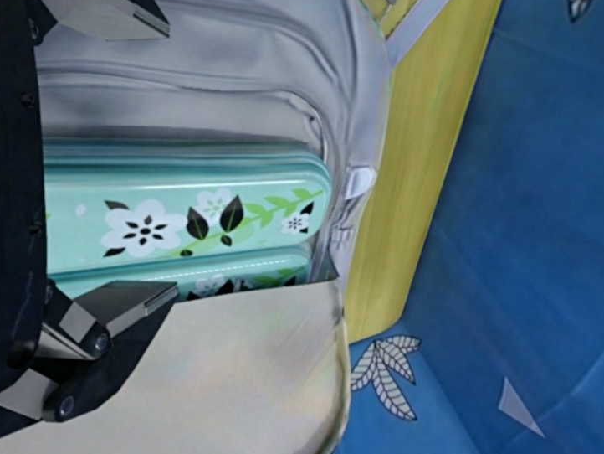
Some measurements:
I need to know: is the spot at pixel (496,408) over 30 inches from the camera? Yes or no?
no

I need to know: is the spot at pixel (488,32) over 9 inches from the camera? Yes or no?
yes

I need to know: is the mint-green floral pencil case near (89,202) over 20 inches from the camera? Yes or no?
no

I need to know: is the spot at pixel (493,193) over 30 inches from the camera? Yes or no?
no

